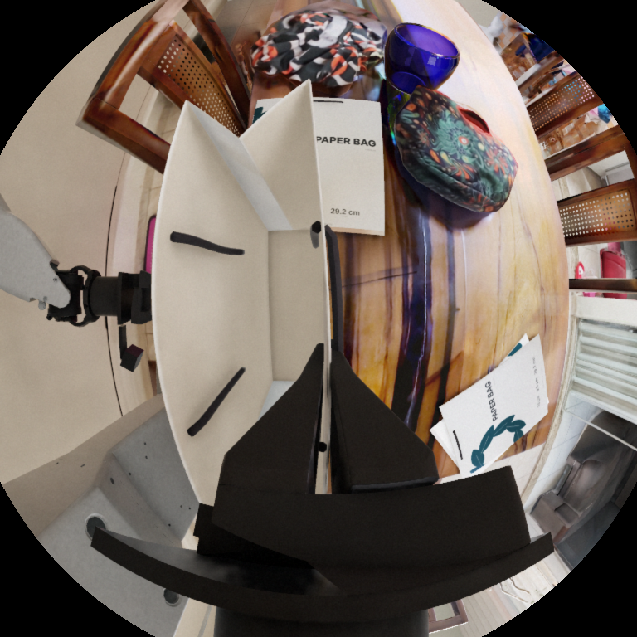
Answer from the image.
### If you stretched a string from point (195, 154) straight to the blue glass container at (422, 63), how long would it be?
It comes to 455 mm.

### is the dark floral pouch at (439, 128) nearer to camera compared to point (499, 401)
yep

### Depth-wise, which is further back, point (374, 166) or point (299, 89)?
It would be point (374, 166).

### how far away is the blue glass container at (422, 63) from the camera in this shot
Close to 235 mm.

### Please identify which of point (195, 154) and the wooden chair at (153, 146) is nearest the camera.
I'd say point (195, 154).

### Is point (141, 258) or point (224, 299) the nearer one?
Point (224, 299), I think.

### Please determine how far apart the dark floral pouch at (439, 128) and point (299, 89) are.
Around 401 mm.

